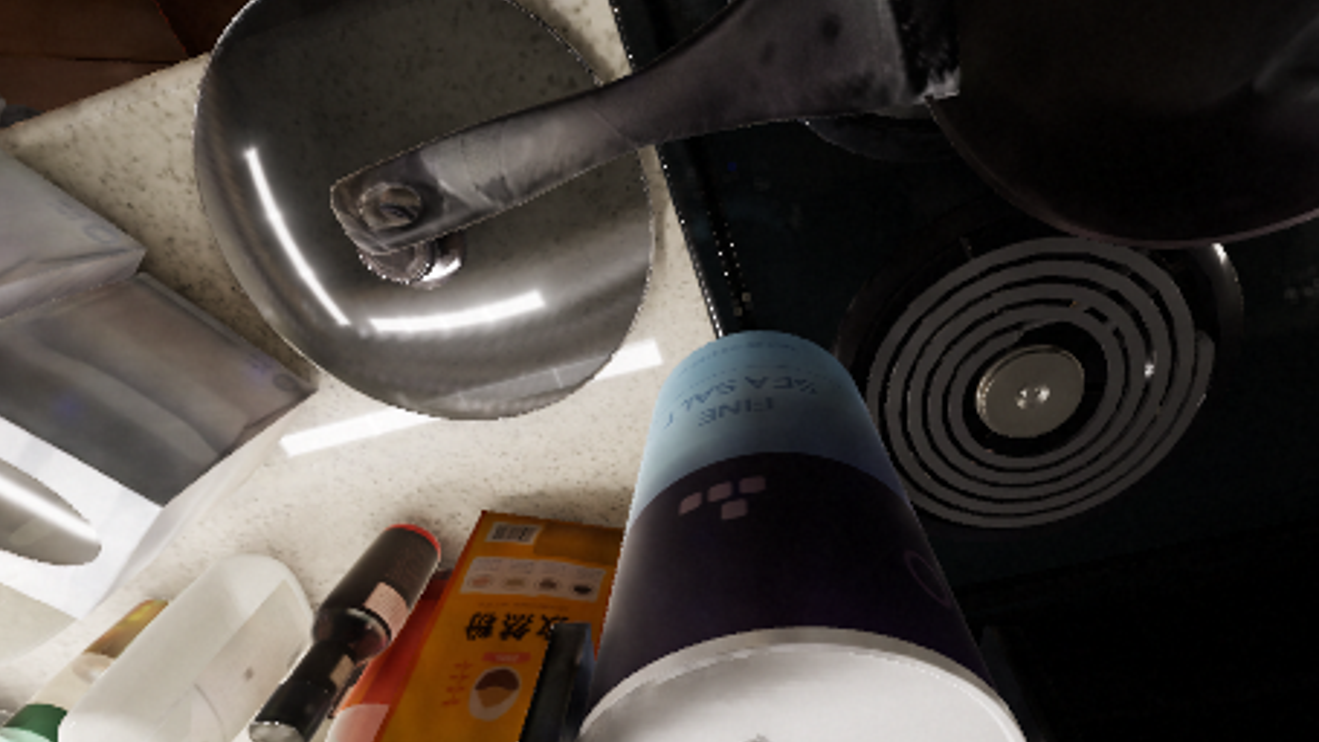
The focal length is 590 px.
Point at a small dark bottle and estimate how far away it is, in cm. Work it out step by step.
Position in the image: (369, 604)
Edges: (333, 586), (397, 636)
Size in pixels = √((397 − 333)² + (636 − 586)²) = 81 px
Physical size ≈ 5.4 cm
Depth = focal length × physical size / size in pixels = 590 × 5.4 / 81 = 39.3 cm
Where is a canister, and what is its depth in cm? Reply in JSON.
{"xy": [795, 685], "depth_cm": 9.5}
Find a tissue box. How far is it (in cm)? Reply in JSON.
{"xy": [160, 427], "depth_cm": 31.2}
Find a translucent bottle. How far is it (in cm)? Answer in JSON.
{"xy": [198, 676], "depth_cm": 39.1}
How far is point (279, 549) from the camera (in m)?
0.470
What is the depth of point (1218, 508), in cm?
38.6
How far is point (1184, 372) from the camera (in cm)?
32.7
